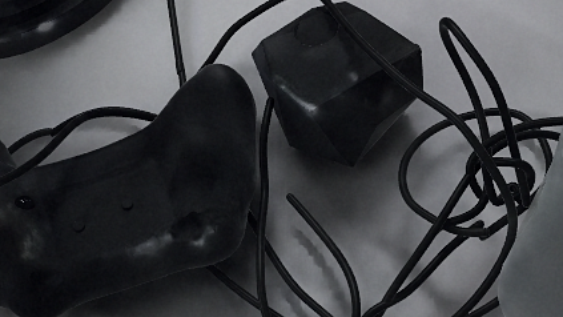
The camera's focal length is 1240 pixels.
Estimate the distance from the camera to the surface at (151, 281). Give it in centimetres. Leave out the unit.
57
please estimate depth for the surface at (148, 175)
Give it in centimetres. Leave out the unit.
54
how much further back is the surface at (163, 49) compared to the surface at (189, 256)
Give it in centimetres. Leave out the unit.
10
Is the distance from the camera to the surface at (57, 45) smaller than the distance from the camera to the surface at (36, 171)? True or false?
False
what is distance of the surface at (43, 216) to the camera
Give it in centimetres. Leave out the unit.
54
